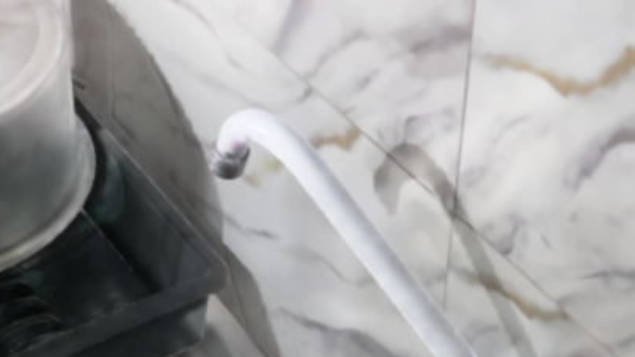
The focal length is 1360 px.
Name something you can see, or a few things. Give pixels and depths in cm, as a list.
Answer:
- white tap spout (285,140): 76.9 cm

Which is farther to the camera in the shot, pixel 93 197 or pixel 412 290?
pixel 93 197

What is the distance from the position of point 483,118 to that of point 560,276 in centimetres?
9.5

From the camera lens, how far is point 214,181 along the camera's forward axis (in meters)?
1.11

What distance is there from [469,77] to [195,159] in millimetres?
429

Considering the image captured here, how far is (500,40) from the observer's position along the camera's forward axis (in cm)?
70.7

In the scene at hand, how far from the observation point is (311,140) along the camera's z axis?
93.3 cm

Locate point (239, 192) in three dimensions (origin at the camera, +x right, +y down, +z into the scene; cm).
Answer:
(-6.1, 1.1, 107.0)

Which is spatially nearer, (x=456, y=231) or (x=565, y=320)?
(x=565, y=320)

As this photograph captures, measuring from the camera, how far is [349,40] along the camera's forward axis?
2.769 feet

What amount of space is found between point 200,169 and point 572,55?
0.52m

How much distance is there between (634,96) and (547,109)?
67 millimetres

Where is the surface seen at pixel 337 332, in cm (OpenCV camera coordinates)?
(1.4, 11.3, 99.5)

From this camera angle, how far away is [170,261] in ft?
3.80

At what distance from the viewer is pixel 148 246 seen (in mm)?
1192

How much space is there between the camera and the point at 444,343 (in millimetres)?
754

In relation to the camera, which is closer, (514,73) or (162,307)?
(514,73)

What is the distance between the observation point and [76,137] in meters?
1.19
